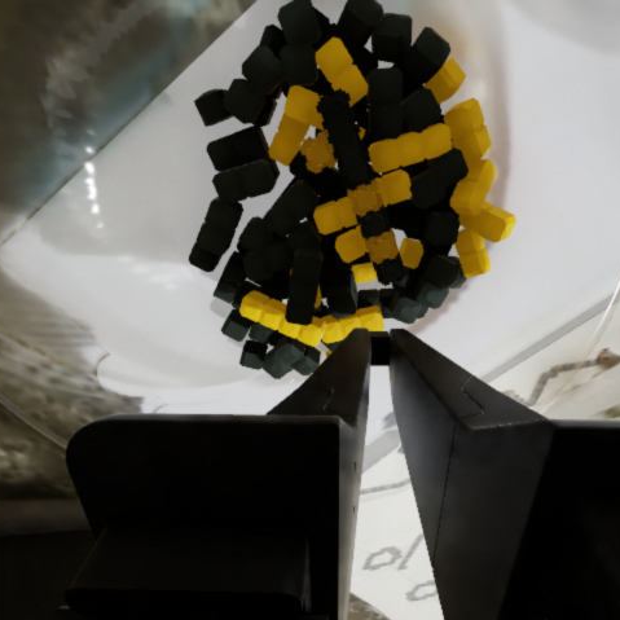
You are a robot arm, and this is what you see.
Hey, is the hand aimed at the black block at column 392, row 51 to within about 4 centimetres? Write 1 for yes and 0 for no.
0
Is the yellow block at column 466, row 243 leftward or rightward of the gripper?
right
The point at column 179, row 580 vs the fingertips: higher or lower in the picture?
lower
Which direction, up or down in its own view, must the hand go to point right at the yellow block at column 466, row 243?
up
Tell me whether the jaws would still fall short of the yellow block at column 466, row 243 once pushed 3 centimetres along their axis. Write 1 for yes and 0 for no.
0
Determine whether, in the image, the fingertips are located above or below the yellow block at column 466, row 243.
below
